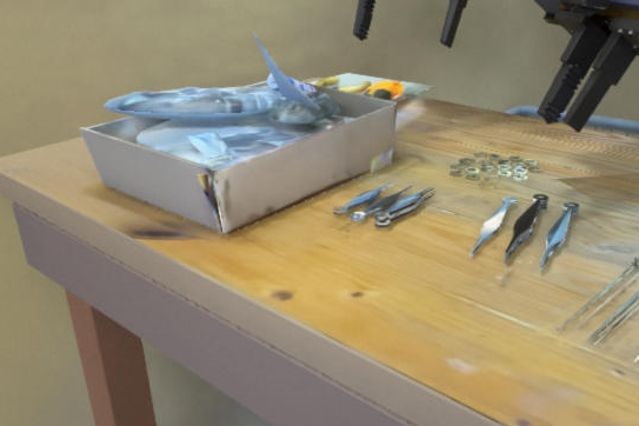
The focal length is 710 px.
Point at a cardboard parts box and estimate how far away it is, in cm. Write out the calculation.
Position in the image: (319, 159)
Edges: (114, 188), (394, 134)
Size in pixels = √((394 - 114)² + (188 - 134)²) = 285 px
Physical size ≈ 22.5 cm
Distance from the camera = focal length · physical size / size in pixels = 710 · 22.5 / 285 = 56.1 cm
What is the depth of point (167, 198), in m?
0.500
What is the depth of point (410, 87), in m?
0.820
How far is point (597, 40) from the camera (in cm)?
48.9
